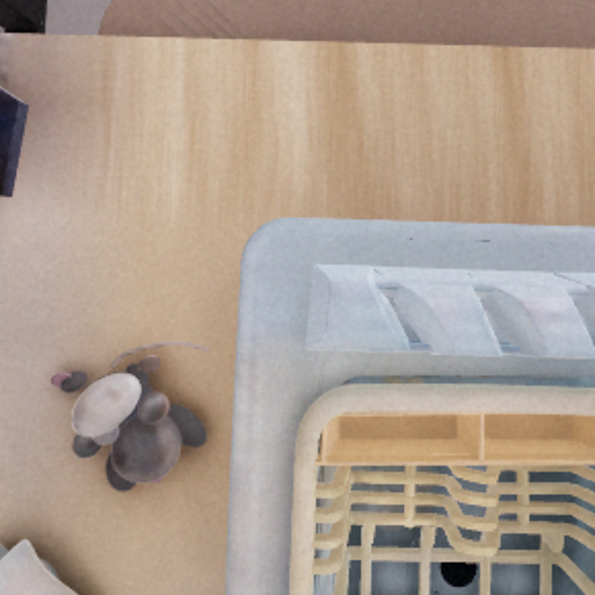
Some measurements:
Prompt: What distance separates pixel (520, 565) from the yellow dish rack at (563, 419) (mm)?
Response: It's about 75 millimeters.

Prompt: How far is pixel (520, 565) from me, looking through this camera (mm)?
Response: 258 millimeters, roughly.

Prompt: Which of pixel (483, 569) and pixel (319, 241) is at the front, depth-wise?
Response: pixel (319, 241)

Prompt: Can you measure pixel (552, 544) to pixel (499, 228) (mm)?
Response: About 137 millimeters, straight-line.

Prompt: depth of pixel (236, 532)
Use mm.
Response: Somewhere near 214 millimeters.

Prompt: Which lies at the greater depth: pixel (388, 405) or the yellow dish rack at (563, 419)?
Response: I think the yellow dish rack at (563, 419).

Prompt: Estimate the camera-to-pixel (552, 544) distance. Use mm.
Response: It's roughly 235 millimeters from the lens.

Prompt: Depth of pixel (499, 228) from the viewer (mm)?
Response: Looks like 196 millimeters.

